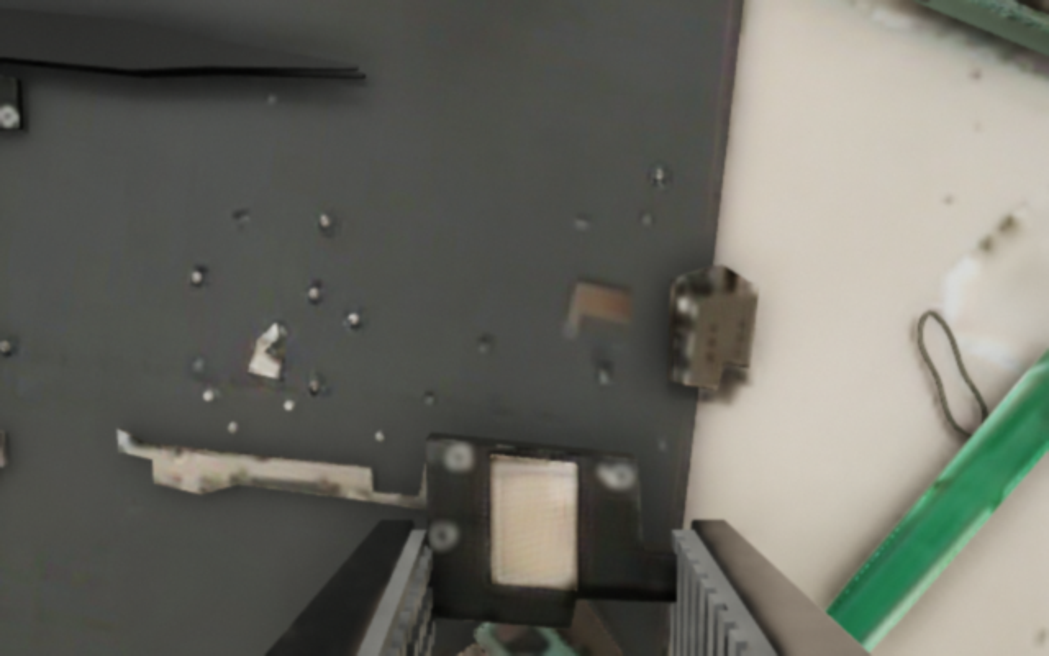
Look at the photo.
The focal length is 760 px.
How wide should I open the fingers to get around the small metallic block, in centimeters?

1.6

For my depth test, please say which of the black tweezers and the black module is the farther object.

black tweezers

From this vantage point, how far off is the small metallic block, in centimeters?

13.4

